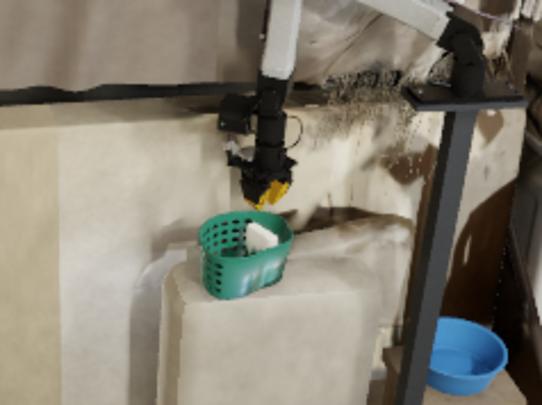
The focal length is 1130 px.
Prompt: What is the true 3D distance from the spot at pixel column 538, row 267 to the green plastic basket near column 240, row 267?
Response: That's roughly 1.01 metres.

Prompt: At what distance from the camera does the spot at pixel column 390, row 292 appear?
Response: It's roughly 2.40 metres from the lens.

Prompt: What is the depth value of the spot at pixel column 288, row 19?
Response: Its depth is about 2.00 metres.

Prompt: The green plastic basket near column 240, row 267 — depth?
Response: 2.14 metres, roughly.

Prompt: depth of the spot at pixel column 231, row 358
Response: It's about 2.27 metres away.

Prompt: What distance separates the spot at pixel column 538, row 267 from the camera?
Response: Estimated at 2.83 metres.

